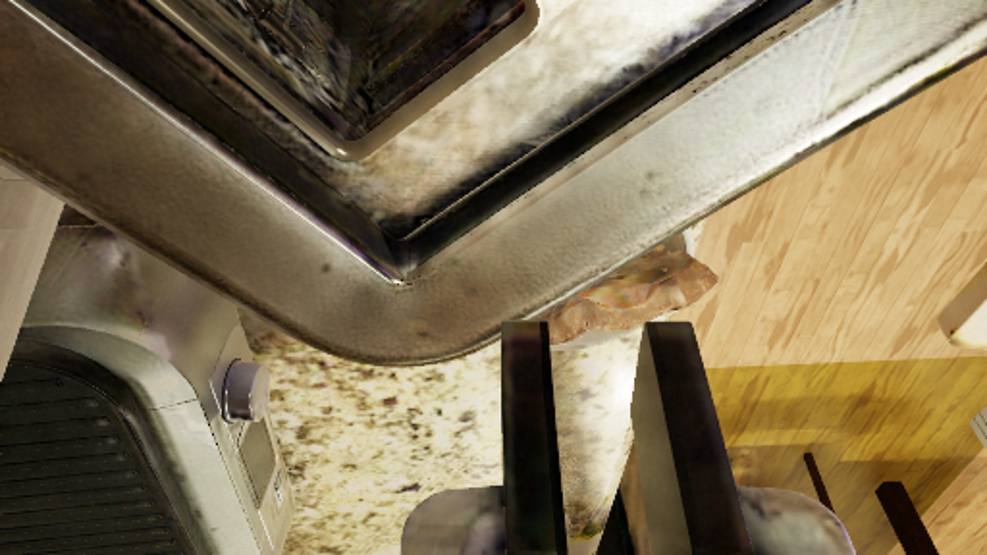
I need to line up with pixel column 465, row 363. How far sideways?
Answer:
0.032 m left.
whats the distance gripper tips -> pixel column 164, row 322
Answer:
0.275 m.
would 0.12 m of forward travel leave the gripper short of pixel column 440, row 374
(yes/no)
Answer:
Yes.
